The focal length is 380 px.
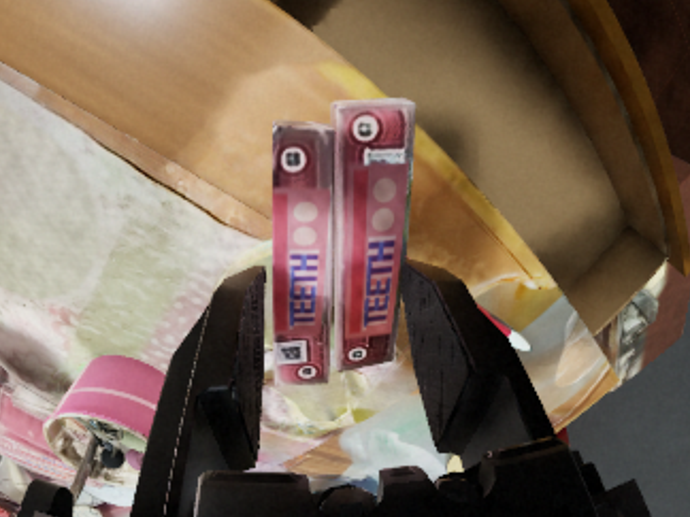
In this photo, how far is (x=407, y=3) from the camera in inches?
7.35

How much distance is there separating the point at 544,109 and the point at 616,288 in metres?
0.19

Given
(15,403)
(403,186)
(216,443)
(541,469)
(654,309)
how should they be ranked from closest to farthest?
(541,469), (216,443), (403,186), (15,403), (654,309)

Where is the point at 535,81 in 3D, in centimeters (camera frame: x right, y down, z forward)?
(13.7, -12.3, 22.4)

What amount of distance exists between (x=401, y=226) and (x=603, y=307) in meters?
0.31

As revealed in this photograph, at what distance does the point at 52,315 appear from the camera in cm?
14.9

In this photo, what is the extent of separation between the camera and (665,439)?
1.09 m

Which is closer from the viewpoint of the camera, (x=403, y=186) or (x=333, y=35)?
(x=403, y=186)

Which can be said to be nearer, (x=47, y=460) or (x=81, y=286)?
(x=81, y=286)

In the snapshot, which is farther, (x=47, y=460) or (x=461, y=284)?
(x=47, y=460)

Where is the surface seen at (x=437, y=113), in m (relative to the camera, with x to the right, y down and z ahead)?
(0.061, -0.093, 0.228)

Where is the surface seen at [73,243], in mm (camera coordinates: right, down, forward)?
(-115, -7, 132)

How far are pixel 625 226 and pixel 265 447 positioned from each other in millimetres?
385

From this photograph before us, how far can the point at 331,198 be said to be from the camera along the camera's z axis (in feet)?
0.29

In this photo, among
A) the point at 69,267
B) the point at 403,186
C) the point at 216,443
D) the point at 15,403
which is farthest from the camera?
the point at 15,403

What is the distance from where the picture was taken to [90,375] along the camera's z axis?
15.1cm

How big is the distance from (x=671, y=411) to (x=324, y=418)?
182.0cm

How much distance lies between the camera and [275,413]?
212mm

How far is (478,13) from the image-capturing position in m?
0.19

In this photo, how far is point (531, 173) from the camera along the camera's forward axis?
263 mm

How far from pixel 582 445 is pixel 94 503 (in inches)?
75.50

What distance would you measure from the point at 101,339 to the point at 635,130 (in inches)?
13.45

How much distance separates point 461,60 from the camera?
21.0cm
